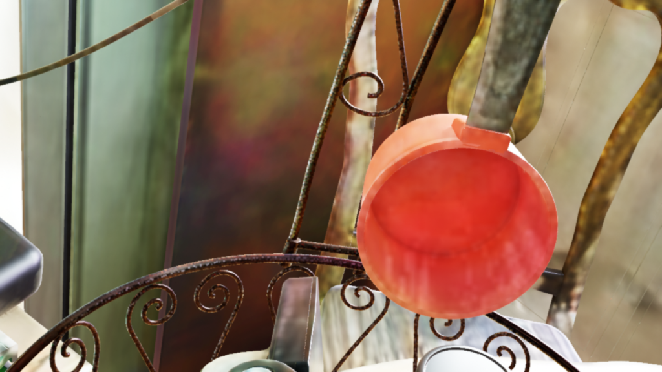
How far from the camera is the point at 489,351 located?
39.68 inches

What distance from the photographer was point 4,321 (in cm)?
52.1

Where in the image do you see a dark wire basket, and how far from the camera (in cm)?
(63, 327), 33.4 cm

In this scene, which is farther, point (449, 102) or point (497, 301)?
point (449, 102)

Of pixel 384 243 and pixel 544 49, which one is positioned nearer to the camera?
pixel 384 243

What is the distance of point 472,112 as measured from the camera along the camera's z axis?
0.193 meters

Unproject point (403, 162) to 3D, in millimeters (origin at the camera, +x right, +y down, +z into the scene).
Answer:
(19, -6, 197)

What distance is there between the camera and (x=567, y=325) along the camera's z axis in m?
1.136

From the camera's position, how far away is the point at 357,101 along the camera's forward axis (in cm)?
99.8

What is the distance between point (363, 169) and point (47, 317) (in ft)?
1.690

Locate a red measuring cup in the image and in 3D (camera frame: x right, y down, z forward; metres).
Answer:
(437, 216), at (0.034, 0.010, 0.238)

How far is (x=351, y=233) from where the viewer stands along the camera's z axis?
1.063 m

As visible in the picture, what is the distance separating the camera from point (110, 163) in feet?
3.399

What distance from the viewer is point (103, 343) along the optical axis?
4.007 feet

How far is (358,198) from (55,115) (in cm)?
41.0

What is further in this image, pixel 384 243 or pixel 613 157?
pixel 613 157

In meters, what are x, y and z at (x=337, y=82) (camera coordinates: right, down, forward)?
(0.003, -0.049, 0.359)

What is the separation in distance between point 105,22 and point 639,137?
2.390 feet

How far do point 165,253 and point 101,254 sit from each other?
0.118m
